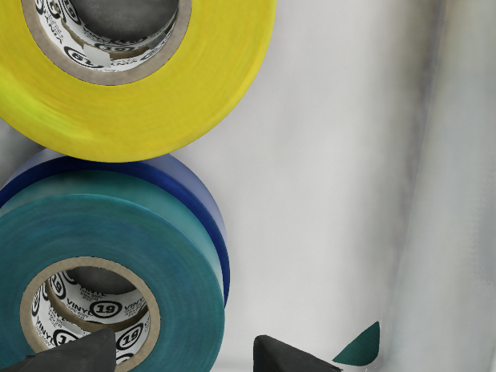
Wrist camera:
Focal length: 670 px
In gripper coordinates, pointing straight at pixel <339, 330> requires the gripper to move down.
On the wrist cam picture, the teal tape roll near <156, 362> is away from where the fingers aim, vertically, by 14 mm down.
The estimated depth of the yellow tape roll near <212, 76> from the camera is 154 mm.
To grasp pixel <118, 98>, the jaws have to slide left.
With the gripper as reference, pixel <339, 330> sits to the right.
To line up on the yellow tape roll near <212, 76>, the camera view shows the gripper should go up.
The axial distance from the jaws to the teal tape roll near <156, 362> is 19 mm.
